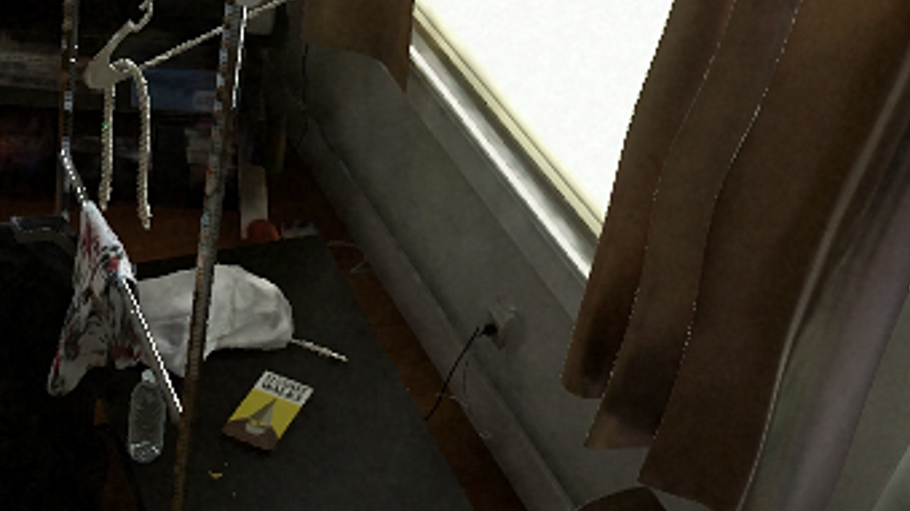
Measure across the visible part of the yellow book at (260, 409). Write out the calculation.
Real span ≈ 10.7 cm
Edge pixels: (244, 398), (288, 429)
Apparent span = sqrt((288 - 244)^2 + (429 - 398)^2) = 54 px
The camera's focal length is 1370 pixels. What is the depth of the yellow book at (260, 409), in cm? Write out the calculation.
Distance = focal length * real span / apparent span = 1370 * 10.7 / 54 = 271.5 cm
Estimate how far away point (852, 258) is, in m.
1.83
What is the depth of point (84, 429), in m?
2.62
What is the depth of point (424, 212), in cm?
344.3
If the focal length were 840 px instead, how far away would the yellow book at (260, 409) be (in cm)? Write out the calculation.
Distance = focal length * real span / apparent span = 840 * 10.7 / 54 = 166.4 cm
